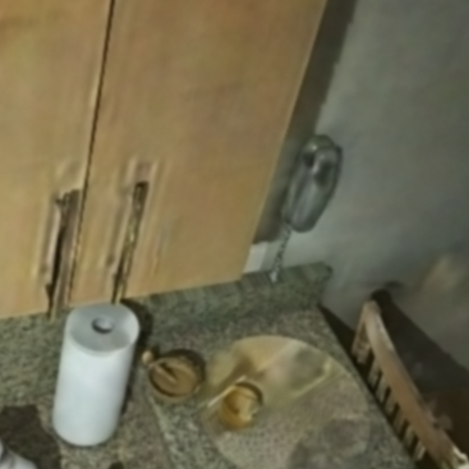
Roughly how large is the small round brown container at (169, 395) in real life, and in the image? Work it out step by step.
Real size ≈ 9.6 cm
Edges: (155, 395), (190, 360)
Apparent size = sqrt((190 - 155)^2 + (395 - 360)^2) = 49 px
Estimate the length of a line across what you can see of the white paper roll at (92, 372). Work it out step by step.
Real size ≈ 13.4 cm
Edges: (59, 365), (127, 380)
Apparent size = sqrt((127 - 59)^2 + (380 - 365)^2) = 70 px
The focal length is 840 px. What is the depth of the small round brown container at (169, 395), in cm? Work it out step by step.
Distance from the camera = focal length * real size / apparent size = 840 * 9.6 / 49 = 164.6 cm
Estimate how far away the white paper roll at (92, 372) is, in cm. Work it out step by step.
Distance from the camera = focal length * real size / apparent size = 840 * 13.4 / 70 = 160.8 cm
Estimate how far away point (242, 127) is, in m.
1.130
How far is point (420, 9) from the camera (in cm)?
161.3
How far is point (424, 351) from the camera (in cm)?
249.4
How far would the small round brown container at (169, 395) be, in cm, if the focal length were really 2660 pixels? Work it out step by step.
Distance from the camera = focal length * real size / apparent size = 2660 * 9.6 / 49 = 521.1 cm
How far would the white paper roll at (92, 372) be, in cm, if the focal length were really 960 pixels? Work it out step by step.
Distance from the camera = focal length * real size / apparent size = 960 * 13.4 / 70 = 183.8 cm
